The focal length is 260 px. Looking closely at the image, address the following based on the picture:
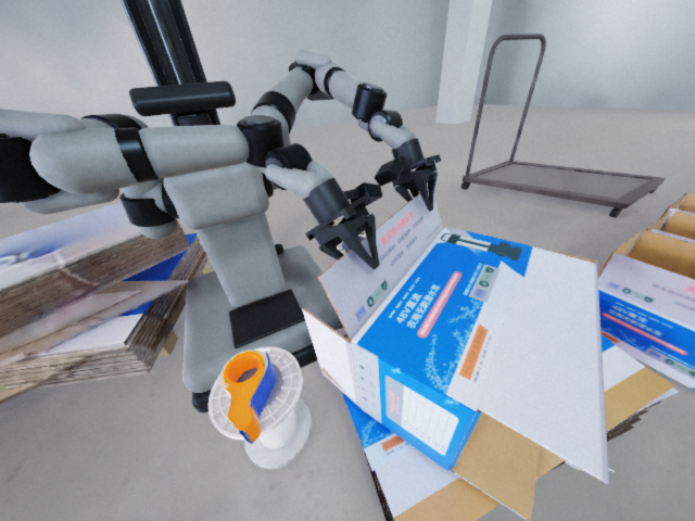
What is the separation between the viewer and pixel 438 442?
386 mm

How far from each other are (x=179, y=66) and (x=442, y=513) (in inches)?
37.55

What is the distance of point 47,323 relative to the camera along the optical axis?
752mm

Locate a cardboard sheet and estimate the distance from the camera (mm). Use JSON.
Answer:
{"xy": [149, 292], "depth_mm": 846}

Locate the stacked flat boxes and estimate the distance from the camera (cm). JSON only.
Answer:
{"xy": [119, 335], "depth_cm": 71.2}

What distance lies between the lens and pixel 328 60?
629 millimetres

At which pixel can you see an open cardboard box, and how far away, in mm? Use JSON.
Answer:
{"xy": [689, 206], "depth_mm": 1010}

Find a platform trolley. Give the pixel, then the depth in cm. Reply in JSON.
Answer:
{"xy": [584, 187], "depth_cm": 160.4}

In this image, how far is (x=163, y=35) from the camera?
50.5 cm

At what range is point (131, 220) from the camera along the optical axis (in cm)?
55.8

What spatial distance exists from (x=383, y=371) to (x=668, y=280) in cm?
83.5

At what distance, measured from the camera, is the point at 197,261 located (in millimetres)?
1164

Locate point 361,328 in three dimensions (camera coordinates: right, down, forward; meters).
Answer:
(0.021, 0.105, 0.397)

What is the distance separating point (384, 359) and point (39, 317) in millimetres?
926

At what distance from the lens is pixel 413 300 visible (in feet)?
1.416

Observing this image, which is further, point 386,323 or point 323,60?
point 323,60

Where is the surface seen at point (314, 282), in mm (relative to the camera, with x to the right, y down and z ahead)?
(-113, 76, 872)

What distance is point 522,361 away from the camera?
329 millimetres

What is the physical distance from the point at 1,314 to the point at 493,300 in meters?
1.103

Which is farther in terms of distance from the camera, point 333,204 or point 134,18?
point 134,18

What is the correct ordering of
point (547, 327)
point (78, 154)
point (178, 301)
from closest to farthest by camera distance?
point (78, 154)
point (547, 327)
point (178, 301)
